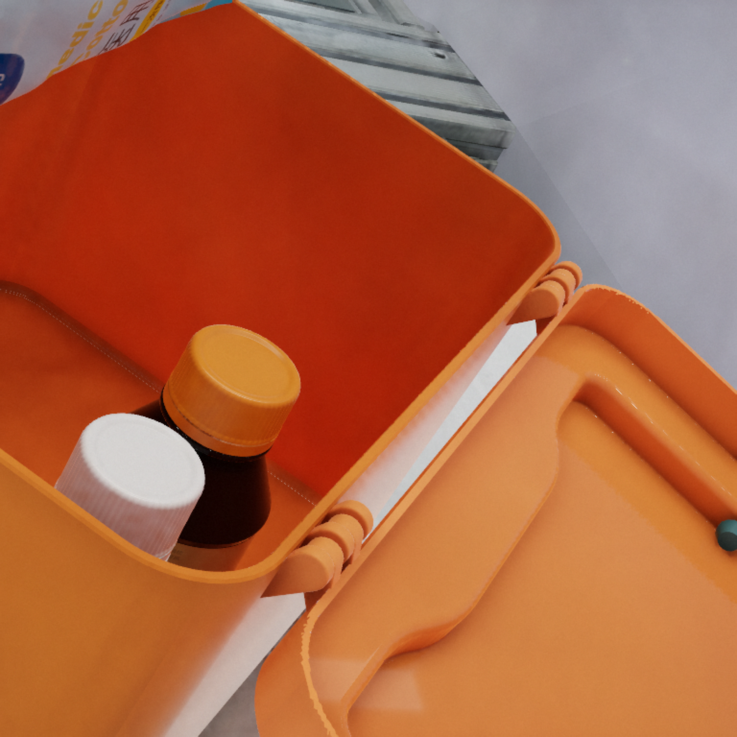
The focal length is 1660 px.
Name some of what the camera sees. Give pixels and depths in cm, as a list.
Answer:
- orange capped bottle [236, 397]: 37.4 cm

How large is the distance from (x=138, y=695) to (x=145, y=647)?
0.014 metres

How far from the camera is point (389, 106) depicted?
18.29 inches

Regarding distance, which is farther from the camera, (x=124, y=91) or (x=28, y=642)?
(x=124, y=91)

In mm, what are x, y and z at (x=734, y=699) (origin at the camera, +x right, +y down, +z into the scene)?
(89, 81, 405)

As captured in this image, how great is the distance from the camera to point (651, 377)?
0.465 meters

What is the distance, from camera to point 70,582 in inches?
11.31

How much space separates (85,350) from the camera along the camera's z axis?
526mm

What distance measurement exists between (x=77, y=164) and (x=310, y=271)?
0.081 m

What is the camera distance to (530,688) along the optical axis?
360 millimetres

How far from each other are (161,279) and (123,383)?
3.6 centimetres

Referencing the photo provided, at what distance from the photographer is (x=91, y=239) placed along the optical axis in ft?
1.700

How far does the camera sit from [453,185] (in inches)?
18.33

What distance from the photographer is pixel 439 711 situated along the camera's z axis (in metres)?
0.337

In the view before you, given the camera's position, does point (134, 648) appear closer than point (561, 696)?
Yes

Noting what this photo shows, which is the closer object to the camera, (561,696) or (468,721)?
(468,721)

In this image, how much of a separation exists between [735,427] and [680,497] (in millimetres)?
26

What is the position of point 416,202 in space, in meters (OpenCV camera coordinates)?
(0.014, -0.047, 0.472)
